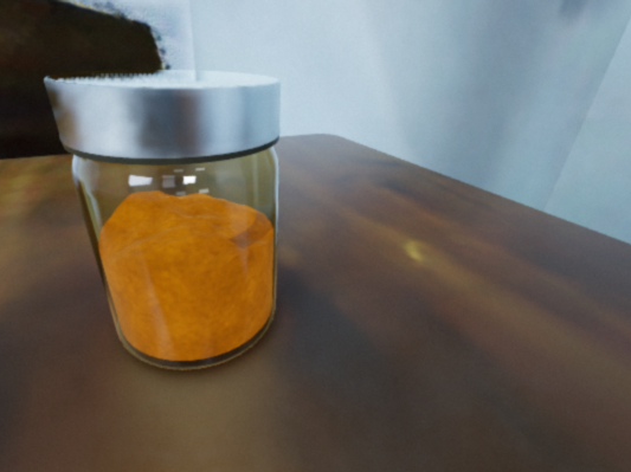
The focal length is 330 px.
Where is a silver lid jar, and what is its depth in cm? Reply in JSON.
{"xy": [213, 247], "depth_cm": 11.9}
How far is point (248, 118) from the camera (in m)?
0.107
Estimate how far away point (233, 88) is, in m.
0.099
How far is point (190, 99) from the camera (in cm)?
9.4
